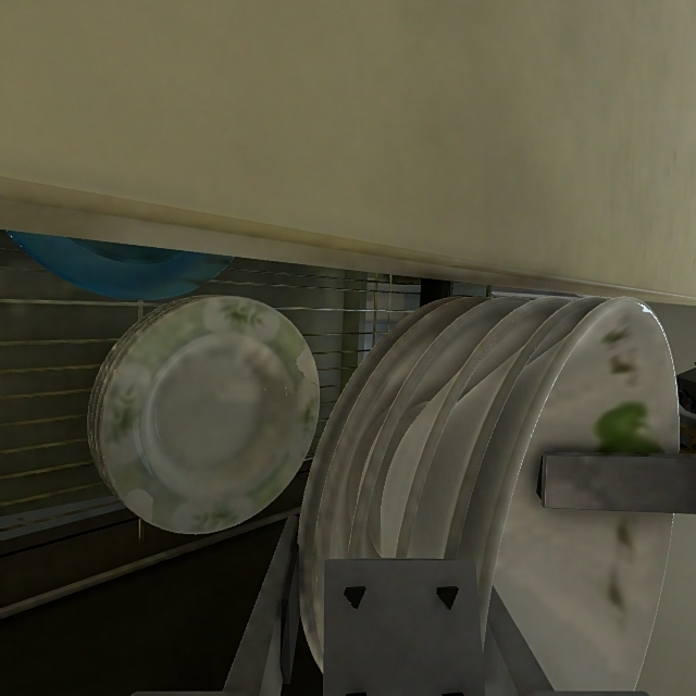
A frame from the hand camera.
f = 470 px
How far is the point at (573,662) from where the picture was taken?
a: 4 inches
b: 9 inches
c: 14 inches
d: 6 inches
b
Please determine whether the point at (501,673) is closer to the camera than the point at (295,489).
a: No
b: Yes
b
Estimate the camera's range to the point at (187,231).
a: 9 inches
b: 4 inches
b
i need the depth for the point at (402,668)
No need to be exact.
3 inches
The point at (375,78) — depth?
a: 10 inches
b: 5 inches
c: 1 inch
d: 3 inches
b
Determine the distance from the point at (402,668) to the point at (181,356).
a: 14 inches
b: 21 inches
a
